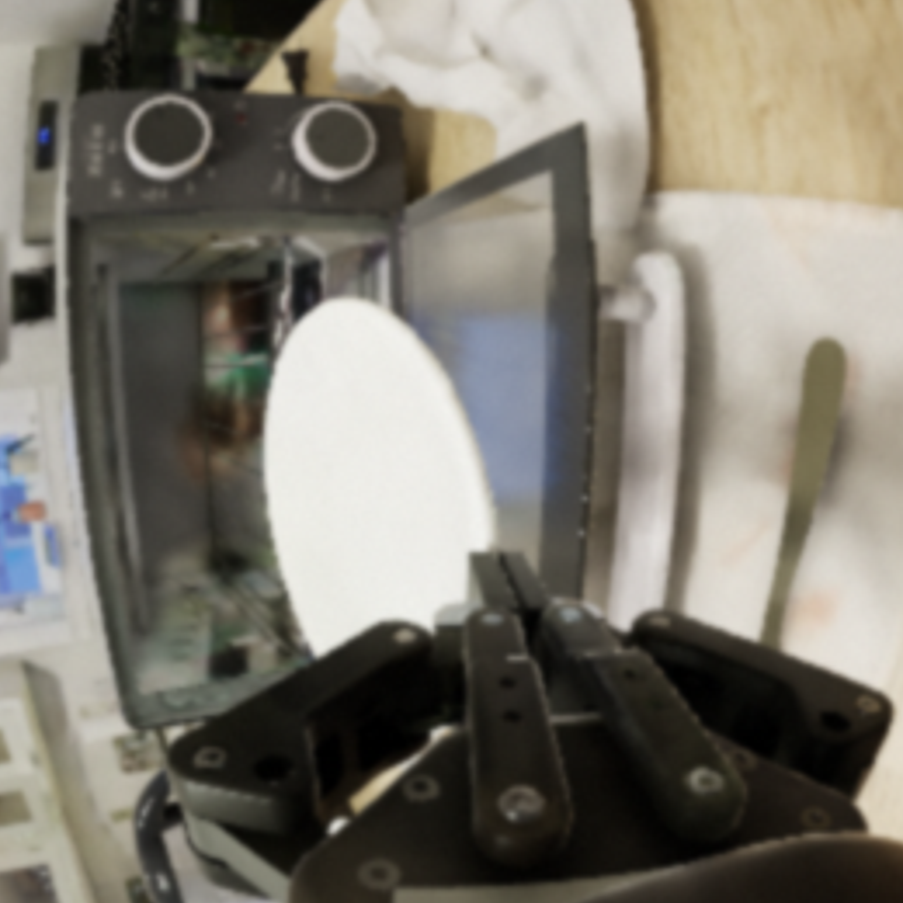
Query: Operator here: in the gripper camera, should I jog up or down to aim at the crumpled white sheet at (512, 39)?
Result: up
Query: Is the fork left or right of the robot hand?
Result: right
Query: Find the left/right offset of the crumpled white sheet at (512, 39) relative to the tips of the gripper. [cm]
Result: 2.8 right
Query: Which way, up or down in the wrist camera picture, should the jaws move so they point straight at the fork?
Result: up
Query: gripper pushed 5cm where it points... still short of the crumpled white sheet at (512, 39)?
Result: yep
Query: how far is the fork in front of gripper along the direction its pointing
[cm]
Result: 1.5
